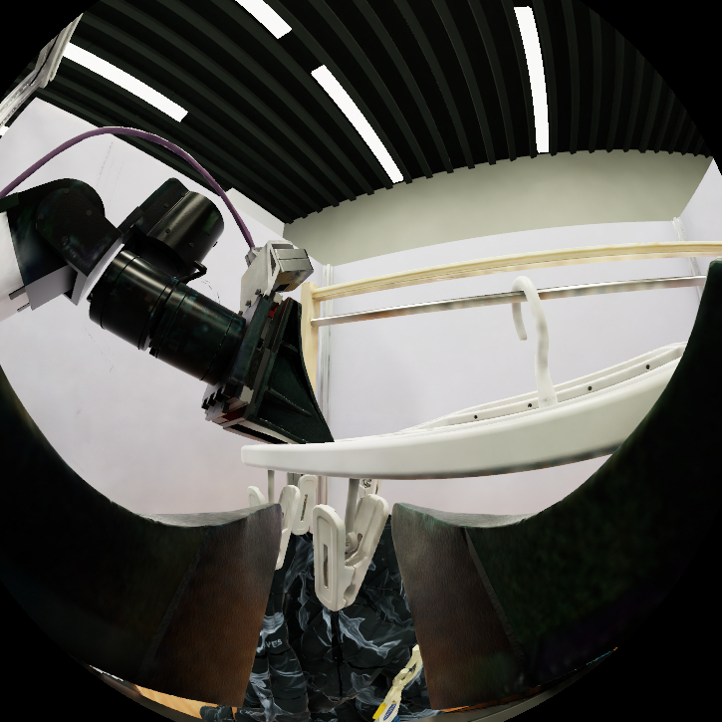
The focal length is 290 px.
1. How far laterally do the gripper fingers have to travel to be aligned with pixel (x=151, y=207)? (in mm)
left: 136 mm
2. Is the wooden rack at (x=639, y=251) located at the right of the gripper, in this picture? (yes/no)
yes
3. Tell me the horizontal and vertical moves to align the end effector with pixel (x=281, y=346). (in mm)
left: 41 mm; up: 22 mm
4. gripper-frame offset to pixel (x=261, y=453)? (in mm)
left: 39 mm; down: 12 mm; forward: 41 mm
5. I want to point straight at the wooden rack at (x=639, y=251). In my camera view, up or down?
up
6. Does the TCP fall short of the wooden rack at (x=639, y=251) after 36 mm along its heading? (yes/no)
yes
